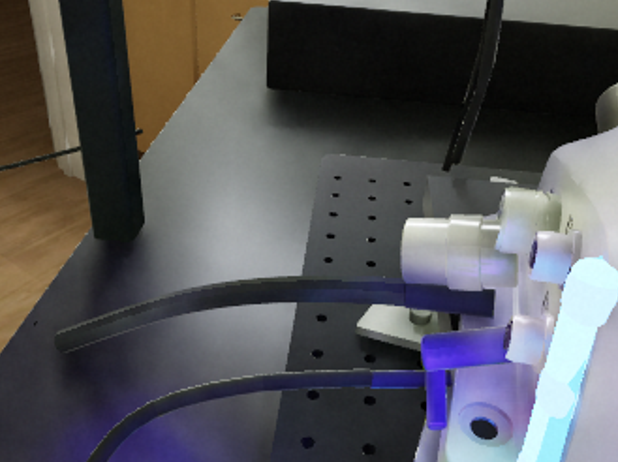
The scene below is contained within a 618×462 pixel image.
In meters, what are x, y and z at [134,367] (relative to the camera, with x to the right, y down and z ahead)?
(-0.084, 0.065, 0.313)

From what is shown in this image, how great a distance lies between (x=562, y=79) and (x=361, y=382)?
49.0cm

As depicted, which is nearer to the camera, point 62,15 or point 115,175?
point 62,15

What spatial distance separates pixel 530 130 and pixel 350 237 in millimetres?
280

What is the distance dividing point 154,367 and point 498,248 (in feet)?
0.596

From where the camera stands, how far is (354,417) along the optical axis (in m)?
0.278

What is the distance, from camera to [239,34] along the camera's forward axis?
2.582 feet

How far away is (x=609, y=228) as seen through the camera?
0.483ft

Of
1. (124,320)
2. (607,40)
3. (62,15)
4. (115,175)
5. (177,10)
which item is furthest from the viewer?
(177,10)

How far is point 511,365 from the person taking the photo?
21.6 centimetres

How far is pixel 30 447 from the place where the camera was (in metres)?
0.274

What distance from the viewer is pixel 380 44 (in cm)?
59.1

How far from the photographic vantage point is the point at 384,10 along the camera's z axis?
0.575 m

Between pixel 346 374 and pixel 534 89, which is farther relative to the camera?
pixel 534 89

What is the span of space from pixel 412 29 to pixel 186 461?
447 mm

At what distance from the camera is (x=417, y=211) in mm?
422

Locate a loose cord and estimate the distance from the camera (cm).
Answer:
(231, 292), 26.6 cm

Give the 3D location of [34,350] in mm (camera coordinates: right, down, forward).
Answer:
(-135, 58, 319)
